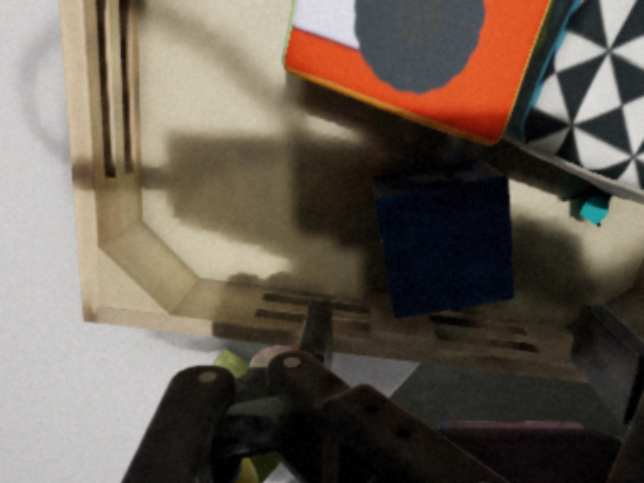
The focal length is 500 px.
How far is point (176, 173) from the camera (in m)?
0.24
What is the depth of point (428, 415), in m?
1.21
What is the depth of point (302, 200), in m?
0.25
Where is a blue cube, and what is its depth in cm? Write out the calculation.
Location: (426, 218)
Endpoints: (382, 247), (511, 226)
Size in the image = √((511 − 382)² + (247 − 226)²) = 131 px
True size ≈ 5.4 cm
Distance = focal length × true size ÷ size in the image = 500 × 5.4 ÷ 131 = 20.6 cm
